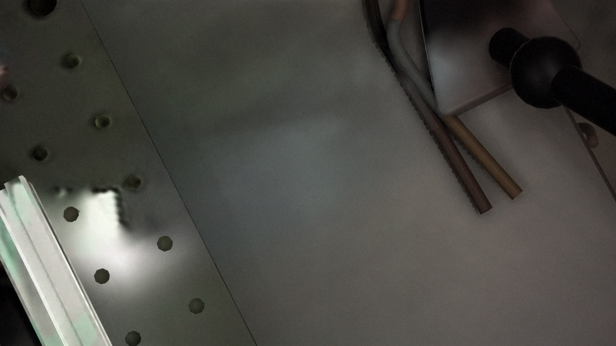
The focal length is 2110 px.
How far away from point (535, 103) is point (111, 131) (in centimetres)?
15.4

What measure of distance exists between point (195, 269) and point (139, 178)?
4.0cm

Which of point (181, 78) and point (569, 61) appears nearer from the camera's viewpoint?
point (569, 61)

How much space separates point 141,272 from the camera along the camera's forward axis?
2.480 feet

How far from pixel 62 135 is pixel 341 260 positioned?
11.1 cm

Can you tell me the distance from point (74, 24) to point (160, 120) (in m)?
0.047

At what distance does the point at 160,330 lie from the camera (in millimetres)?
752

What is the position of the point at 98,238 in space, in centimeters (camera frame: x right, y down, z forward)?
(-7.5, 2.4, 75.9)

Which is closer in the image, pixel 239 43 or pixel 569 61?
pixel 569 61

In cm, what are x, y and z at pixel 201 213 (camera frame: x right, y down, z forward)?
(-3.9, 1.5, 77.1)

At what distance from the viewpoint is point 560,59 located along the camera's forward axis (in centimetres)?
72.6

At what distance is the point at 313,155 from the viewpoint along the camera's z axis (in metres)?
0.772

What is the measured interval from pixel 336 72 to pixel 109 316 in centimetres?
12.2

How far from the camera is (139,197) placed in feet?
2.496

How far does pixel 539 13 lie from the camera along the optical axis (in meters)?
0.764

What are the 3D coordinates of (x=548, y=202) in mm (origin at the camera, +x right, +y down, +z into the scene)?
(87, 11, 764)

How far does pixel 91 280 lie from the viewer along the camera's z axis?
0.756 m

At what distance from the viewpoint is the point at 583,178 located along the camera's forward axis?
0.765m

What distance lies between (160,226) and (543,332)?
14.3 centimetres

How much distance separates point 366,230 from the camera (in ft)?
2.515
